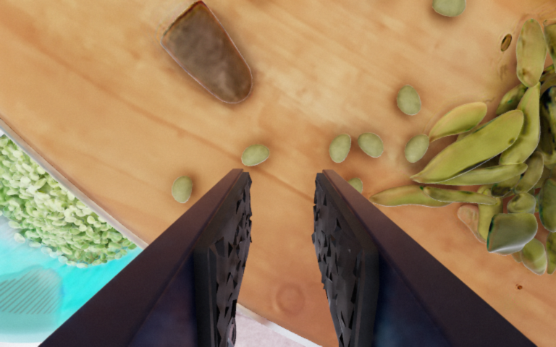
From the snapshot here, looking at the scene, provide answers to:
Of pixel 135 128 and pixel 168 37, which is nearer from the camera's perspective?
pixel 168 37

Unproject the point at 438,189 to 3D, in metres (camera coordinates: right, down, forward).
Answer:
(0.074, 0.007, 0.121)

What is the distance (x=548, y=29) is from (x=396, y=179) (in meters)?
0.09

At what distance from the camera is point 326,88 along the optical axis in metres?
0.12

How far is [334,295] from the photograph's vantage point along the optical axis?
0.174ft

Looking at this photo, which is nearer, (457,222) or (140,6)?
(140,6)

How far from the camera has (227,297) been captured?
50 mm

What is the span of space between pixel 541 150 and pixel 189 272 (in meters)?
0.15

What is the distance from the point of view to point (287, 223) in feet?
0.45

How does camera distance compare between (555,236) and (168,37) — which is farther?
(555,236)

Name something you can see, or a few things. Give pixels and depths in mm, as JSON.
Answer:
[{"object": "shelled bean", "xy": [179, 194], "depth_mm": 126}, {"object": "pod", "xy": [523, 144], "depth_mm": 109}]

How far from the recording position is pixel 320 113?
0.412 ft

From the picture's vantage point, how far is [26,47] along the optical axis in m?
0.12

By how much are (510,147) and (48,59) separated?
0.21 meters

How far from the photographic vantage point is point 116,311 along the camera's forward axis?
0.02m

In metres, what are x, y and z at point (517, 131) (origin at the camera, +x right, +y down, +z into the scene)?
(0.098, -0.017, 0.107)

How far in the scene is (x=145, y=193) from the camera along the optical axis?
135 millimetres

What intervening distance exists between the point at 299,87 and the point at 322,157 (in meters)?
0.04
